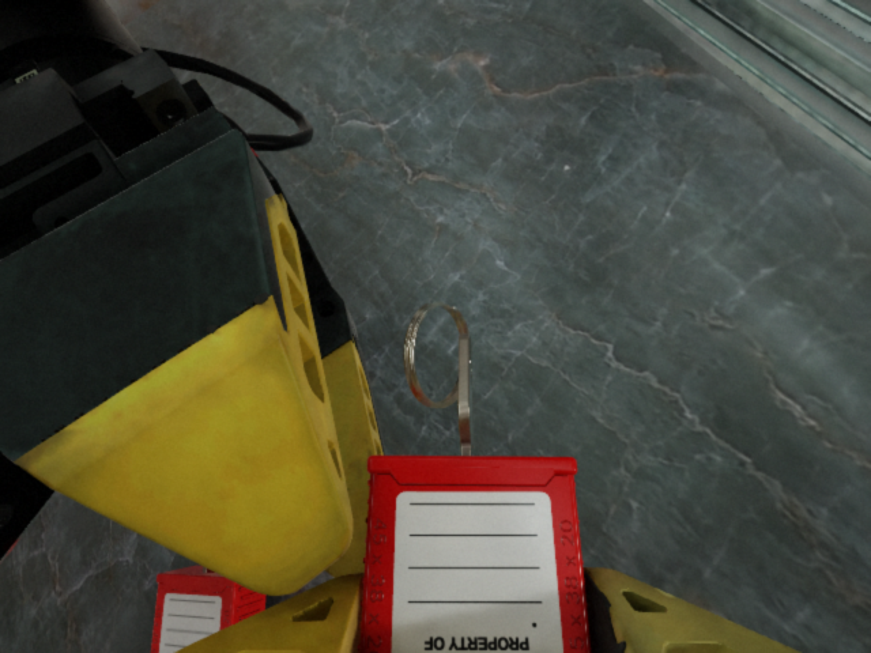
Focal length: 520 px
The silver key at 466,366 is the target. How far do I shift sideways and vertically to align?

0.1 cm left and 3.4 cm up.

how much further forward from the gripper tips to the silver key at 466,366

Around 2.2 cm to go.

